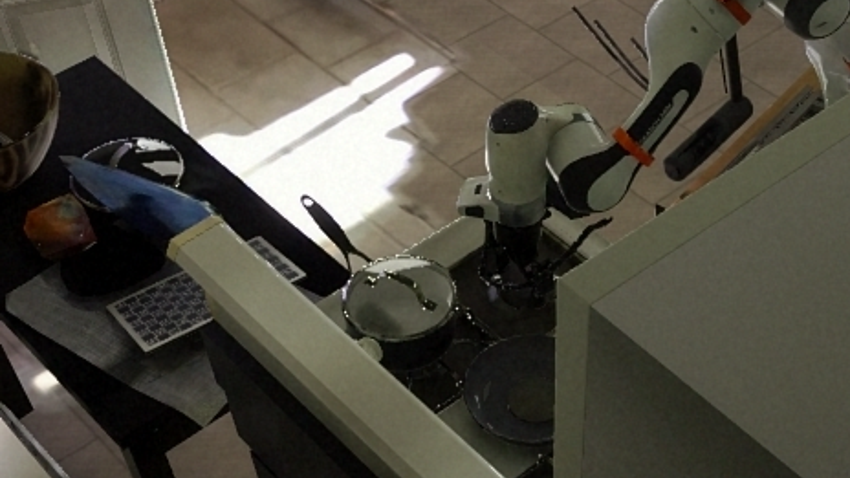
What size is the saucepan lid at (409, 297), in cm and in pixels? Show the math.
True size ≈ 16.7 cm
Edges: (343, 297), (457, 297)
Size in pixels = 457 - 343 = 114 px
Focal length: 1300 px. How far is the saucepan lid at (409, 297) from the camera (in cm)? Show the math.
Distance = focal length · true size / size in pixels = 1300 · 16.7 / 114 = 190.4 cm
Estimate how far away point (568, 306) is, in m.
1.017
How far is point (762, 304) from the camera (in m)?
0.998
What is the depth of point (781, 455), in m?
0.910
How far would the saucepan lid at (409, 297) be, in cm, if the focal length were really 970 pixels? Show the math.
Distance = focal length · true size / size in pixels = 970 · 16.7 / 114 = 142.1 cm
